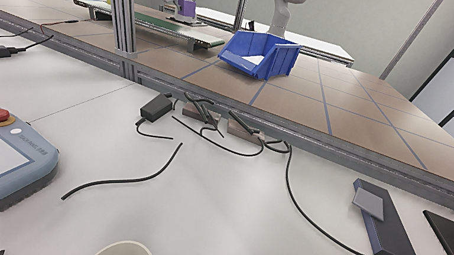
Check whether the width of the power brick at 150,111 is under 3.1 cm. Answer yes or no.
no
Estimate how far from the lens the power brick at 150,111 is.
about 49.7 cm
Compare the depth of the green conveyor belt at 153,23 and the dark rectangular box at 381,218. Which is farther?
the green conveyor belt
